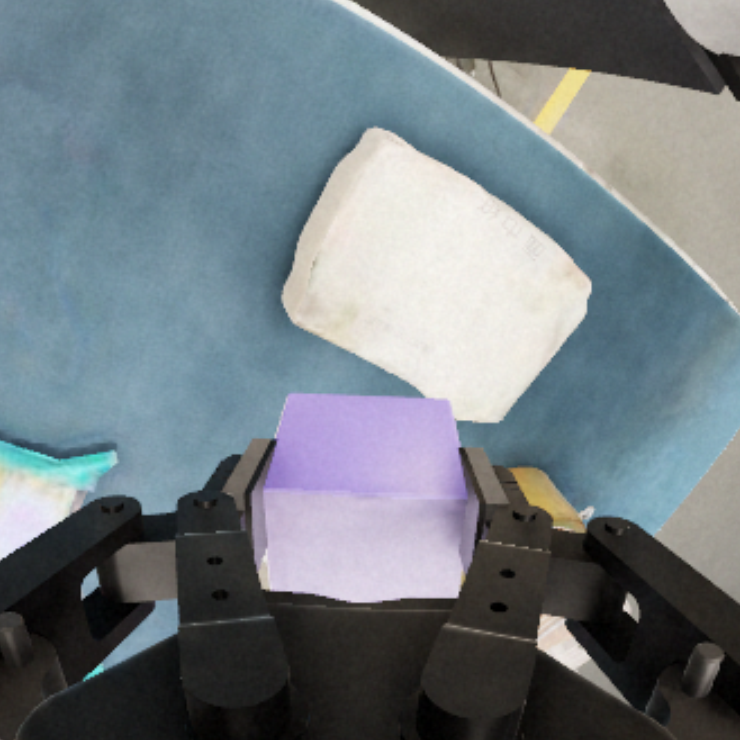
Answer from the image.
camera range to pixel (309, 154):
24.3 cm
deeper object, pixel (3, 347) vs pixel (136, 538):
pixel (3, 347)
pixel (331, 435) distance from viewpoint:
15.5 cm
